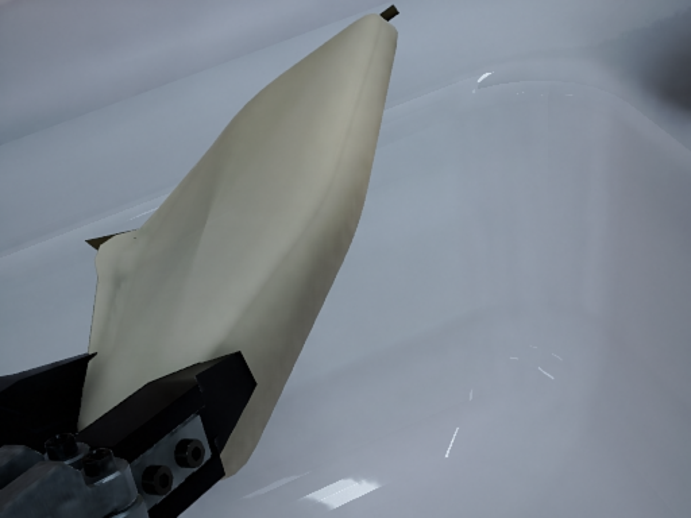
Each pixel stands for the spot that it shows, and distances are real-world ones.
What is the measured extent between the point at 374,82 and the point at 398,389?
0.217 m

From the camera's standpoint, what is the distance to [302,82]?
1.009 feet

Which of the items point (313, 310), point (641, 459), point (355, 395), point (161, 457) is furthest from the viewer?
point (355, 395)

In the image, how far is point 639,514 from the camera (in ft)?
1.510

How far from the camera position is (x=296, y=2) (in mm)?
508

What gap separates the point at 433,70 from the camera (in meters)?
0.473

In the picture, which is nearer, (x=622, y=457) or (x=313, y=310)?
(x=313, y=310)

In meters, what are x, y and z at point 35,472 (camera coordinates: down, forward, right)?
(0.034, 0.211, -0.049)

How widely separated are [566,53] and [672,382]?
0.118m

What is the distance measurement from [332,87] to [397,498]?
23.9 centimetres

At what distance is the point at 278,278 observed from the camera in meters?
0.287

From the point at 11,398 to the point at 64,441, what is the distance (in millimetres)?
53

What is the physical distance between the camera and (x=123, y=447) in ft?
0.782

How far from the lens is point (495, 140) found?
474 millimetres

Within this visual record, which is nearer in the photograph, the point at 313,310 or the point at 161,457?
the point at 161,457

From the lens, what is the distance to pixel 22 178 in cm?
47.1

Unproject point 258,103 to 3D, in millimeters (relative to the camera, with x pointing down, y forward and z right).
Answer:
(-36, 312, -20)

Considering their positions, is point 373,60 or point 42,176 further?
point 42,176

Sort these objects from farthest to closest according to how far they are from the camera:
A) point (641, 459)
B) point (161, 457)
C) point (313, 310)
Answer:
point (641, 459)
point (313, 310)
point (161, 457)

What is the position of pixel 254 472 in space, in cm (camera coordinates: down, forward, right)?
(7.9, 49.7, -3.4)

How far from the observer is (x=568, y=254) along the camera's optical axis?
1.595 ft

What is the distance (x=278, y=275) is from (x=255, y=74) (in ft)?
0.733

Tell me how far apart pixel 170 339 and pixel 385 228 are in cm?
20.4
